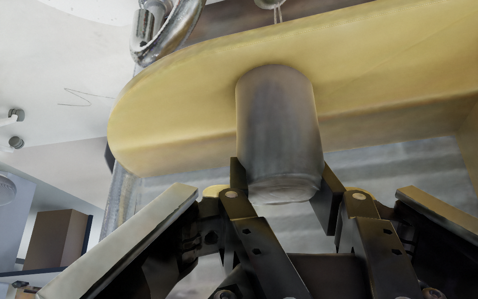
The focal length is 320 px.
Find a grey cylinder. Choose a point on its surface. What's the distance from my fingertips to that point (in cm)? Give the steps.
Where the fingertips would meet: at (275, 170), depth ≈ 16.9 cm
Grey cylinder: at (270, 121), depth ≈ 15.0 cm
Ahead = object depth − fingertip depth = 15.0 − 16.9 = -1.9 cm
Right of the fingertips ≈ -0.5 cm
Down from the fingertips ≈ -2.4 cm
Distance = √(ahead² + right² + down²) = √((-1.9)² + (-0.5)² + (-2.4)²) = 3.1 cm
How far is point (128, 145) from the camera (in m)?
0.243
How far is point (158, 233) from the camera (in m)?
0.096
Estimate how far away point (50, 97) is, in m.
1.530
